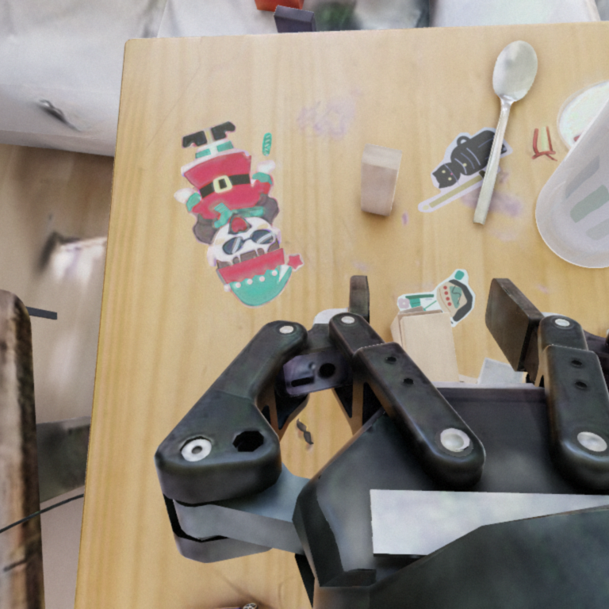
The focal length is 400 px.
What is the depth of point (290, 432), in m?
0.301
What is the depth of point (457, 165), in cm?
33.5
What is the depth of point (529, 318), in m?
0.132
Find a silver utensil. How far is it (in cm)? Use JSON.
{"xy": [512, 78], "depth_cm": 34.5}
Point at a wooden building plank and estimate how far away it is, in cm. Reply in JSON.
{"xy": [377, 186], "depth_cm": 28.2}
